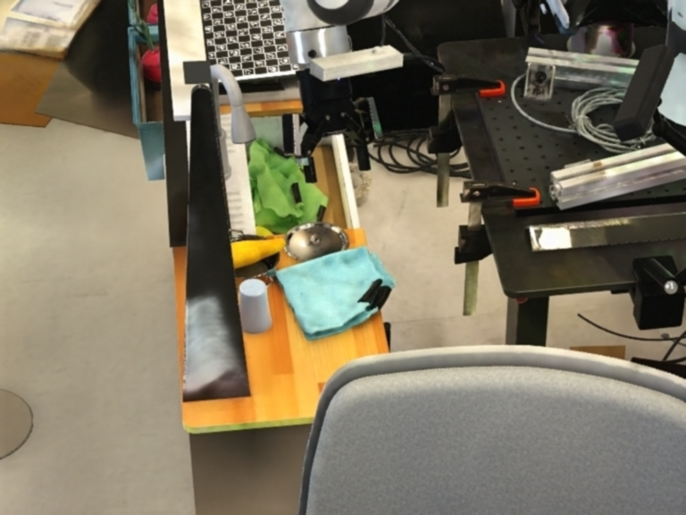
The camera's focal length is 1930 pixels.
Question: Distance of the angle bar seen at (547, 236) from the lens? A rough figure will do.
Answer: The angle bar seen at (547, 236) sits about 2.6m away.

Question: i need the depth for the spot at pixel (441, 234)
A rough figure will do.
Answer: I'd estimate 3.8m.

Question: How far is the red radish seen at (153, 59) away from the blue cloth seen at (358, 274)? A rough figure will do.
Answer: I'd say 0.5m.

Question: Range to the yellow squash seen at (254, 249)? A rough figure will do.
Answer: The yellow squash seen at (254, 249) sits about 2.8m away.

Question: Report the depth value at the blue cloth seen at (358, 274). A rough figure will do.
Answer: About 2.8m.

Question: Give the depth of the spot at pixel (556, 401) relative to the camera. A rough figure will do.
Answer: Depth: 2.0m.

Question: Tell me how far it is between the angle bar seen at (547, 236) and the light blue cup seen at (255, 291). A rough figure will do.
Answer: Close to 0.4m.

